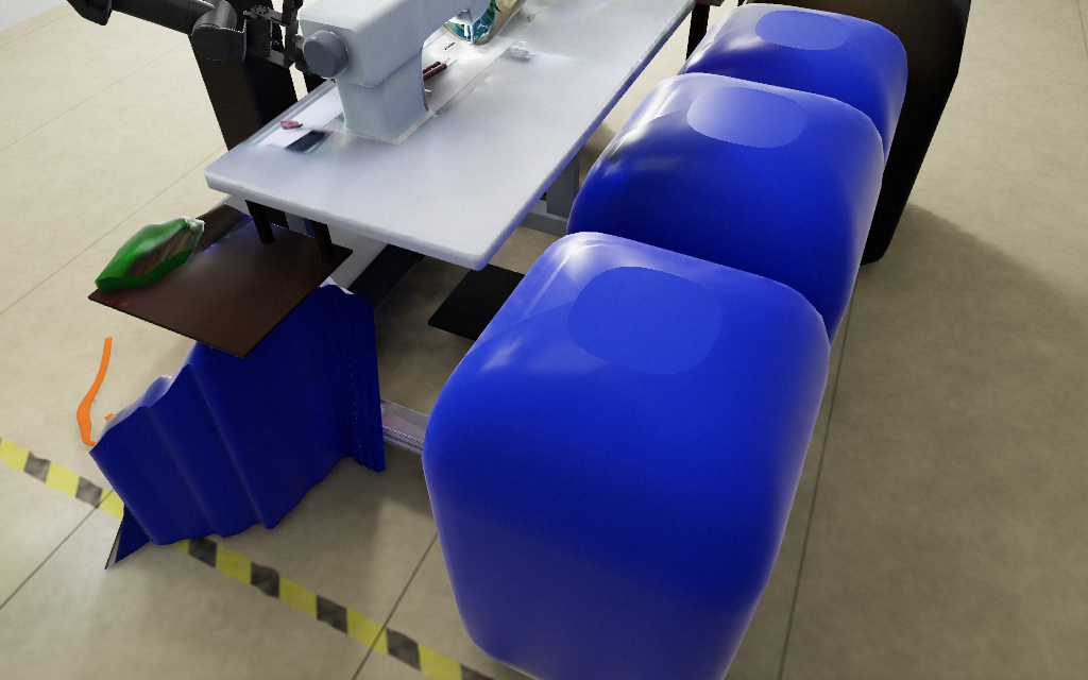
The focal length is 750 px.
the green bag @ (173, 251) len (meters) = 0.2
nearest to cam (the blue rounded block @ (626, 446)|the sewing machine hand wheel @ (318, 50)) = blue rounded block
